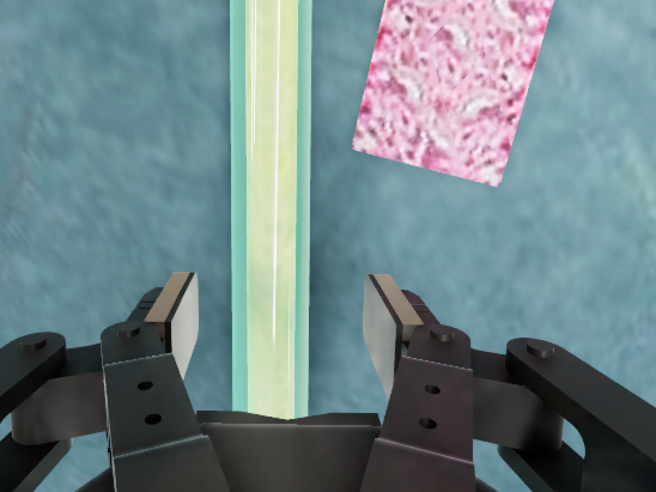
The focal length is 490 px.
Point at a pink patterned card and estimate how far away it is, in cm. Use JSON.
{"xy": [465, 47], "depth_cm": 17.2}
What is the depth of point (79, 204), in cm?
18.5
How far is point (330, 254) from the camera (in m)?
0.188
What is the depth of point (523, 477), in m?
0.097
